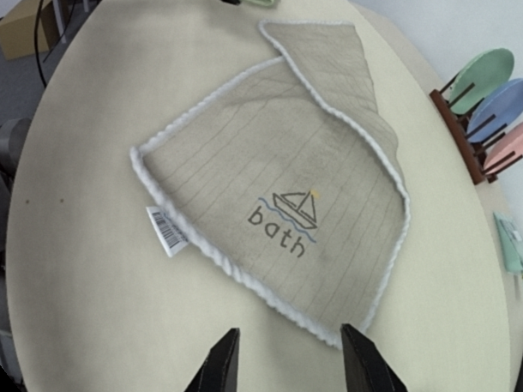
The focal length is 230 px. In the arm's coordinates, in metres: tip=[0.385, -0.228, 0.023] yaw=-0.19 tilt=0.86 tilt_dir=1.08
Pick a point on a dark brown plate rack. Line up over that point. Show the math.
Dark brown plate rack: at (465, 150)
Spot straight below the gripper: (258, 317)
Error right in the image ≈ 0.382 m
Error up in the image ≈ 0.216 m
Image right, in the arm's axes = (cos(yaw), sin(yaw)) = (cos(-0.19), sin(-0.19)) = (0.982, -0.189)
Image up, in the arm's axes = (-sin(yaw), cos(yaw)) = (0.189, 0.982)
Move = error right × image right + error up × image up = 0.382 × (0.982, -0.189) + 0.216 × (0.189, 0.982) = (0.416, 0.140) m
Goal = tip + move = (0.385, -0.228) + (0.416, 0.140) = (0.801, -0.088) m
Length of the move = √(0.416² + 0.140²) = 0.439 m
Lined up before the move (within 0.02 m)? 0.439 ≥ 0.02, so no
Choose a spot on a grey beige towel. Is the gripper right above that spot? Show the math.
Grey beige towel: at (268, 213)
Spot straight below the gripper: (258, 317)
Error right in the image ≈ 0.005 m
Error up in the image ≈ 0.075 m
Image right, in the arm's axes = (cos(yaw), sin(yaw)) = (cos(-0.19), sin(-0.19)) = (0.982, -0.189)
Image up, in the arm's axes = (-sin(yaw), cos(yaw)) = (0.189, 0.982)
Move = error right × image right + error up × image up = 0.005 × (0.982, -0.189) + 0.075 × (0.189, 0.982) = (0.019, 0.073) m
Goal = tip + move = (0.385, -0.228) + (0.019, 0.073) = (0.404, -0.155) m
Length of the move = √(0.019² + 0.073²) = 0.075 m
Lined up (within 0.02 m)? 0.075 ≥ 0.02, so no
